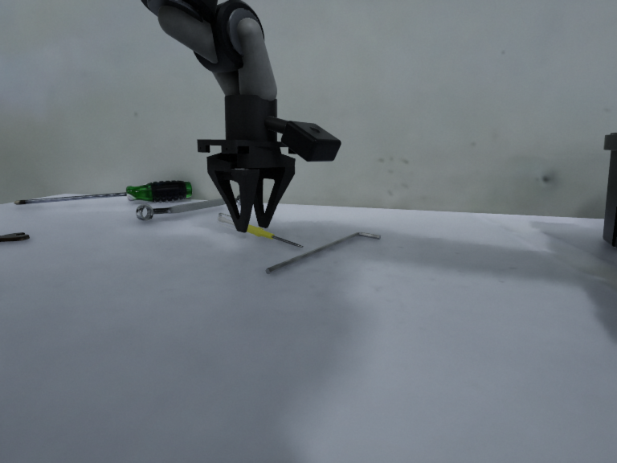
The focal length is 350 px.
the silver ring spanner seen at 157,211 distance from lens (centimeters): 48
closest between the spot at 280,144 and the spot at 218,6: spot at 218,6
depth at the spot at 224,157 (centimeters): 39
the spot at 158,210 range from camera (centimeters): 48
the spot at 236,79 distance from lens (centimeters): 36
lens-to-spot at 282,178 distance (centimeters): 39
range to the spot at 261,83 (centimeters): 35
